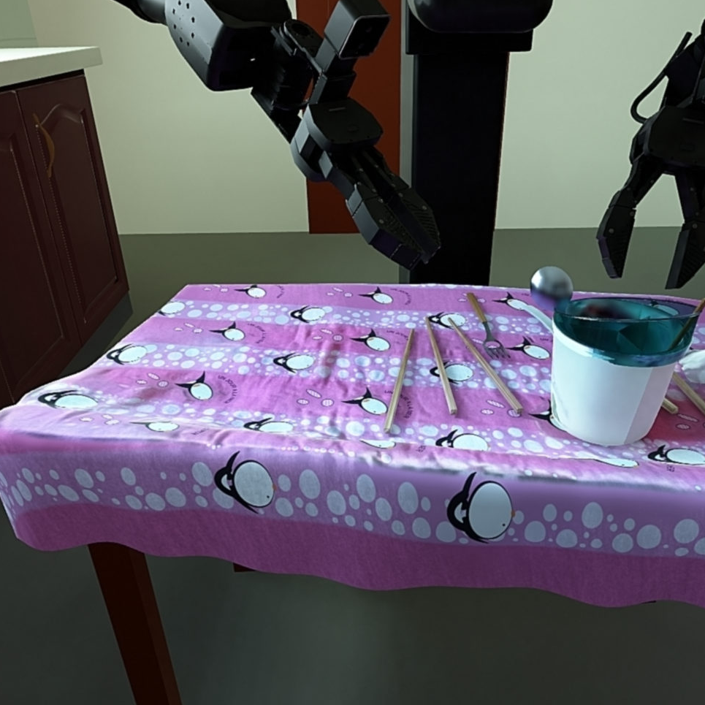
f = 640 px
Distance of the wooden chopstick at (x=482, y=361) from the lens? A rough figure will do. Say it as you would aloud.
seventy-seven centimetres
Under 90 centimetres from the camera, the white utensil holder at (x=637, y=365)? Reply YES or NO.
YES
How far apart are the steel spoon at (x=553, y=293) and the wooden chopstick at (x=482, y=361) in real space, point to point? A rough figure will do. Say it as you would aloud.
seventeen centimetres
Which object lies further away from the lens, point (x=470, y=197) or point (x=546, y=285)?
point (x=470, y=197)
Tell me if point (x=268, y=25) is nearer to the camera than 100 centimetres. Reply YES or NO.
YES
What distance separates the steel spoon at (x=553, y=293) from the camera? A rough figure will do. Say it as you would aloud.
sixty-two centimetres
Depth ordering question: point (x=431, y=3) in front of point (x=242, y=19) relative to the camera? Reply YES or NO.
NO
Estimate how far from the lens point (x=685, y=178) is. A rough figure will do. Say it as you would aloud.
sixty-eight centimetres
